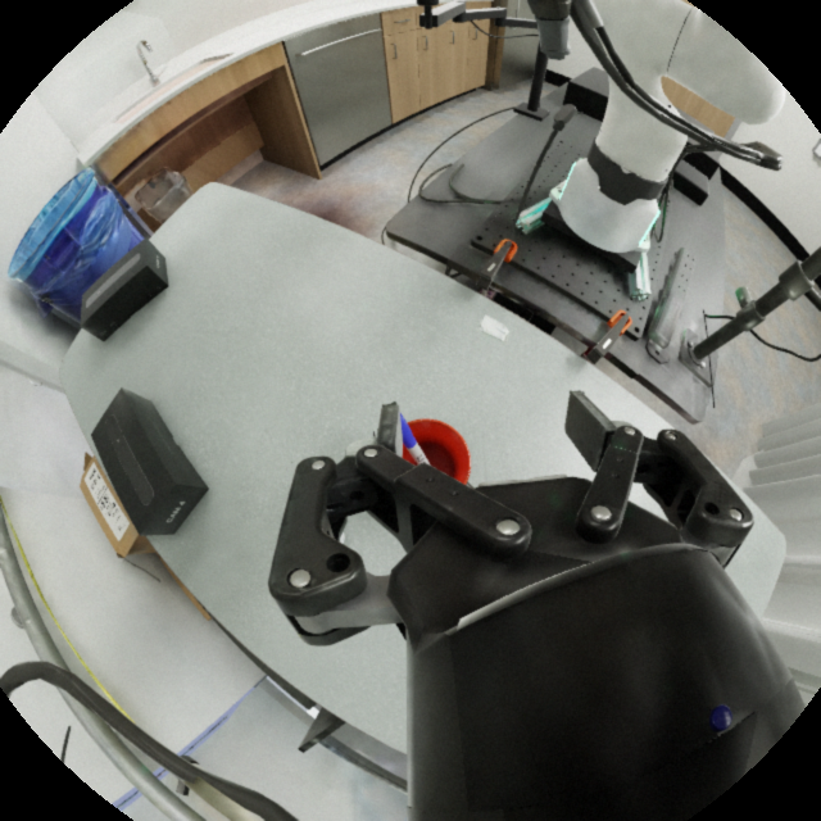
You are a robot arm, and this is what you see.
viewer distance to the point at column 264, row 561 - 0.387 m.
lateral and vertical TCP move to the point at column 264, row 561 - 0.228 m left, then 0.274 m down.
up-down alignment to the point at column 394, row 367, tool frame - 0.074 m down.
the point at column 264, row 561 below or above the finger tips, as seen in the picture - Below.
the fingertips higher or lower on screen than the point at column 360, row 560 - Higher.
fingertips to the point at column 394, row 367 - 0.286 m.
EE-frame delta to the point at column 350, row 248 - 0.137 m left, then 0.086 m up, then 0.417 m forward.
